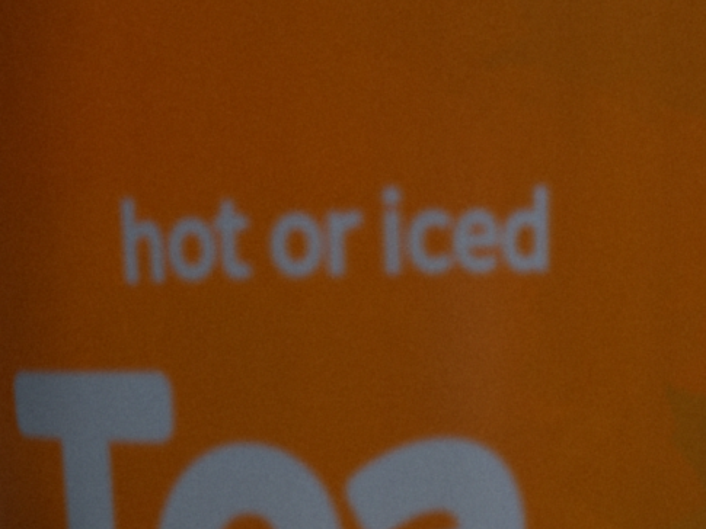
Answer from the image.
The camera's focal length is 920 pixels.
Question: Estimate how far from the lens pixel (264,275) is.
Answer: 2.1 in

Question: What's the straight distance from pixel (264,275) over to pixel (373,111)?
Answer: 0.5 in

Question: How much distance separates the camera from pixel (233,92)?
Answer: 2.1 in

Question: Estimate, in the real 3D scene, the distance from pixel (18,369) to pixel (683,141).
Answer: 1.9 in

Question: How far into the scene is pixel (41,343), counting from the camera?
Answer: 2.4 in

Question: Compute the depth of pixel (668,419) in camera coordinates.
Answer: 2.3 in

Question: Range to pixel (373,111)?
Answer: 2.1 in

Question: What's the distance from my viewpoint to pixel (683,141)?
Answer: 2.3 in

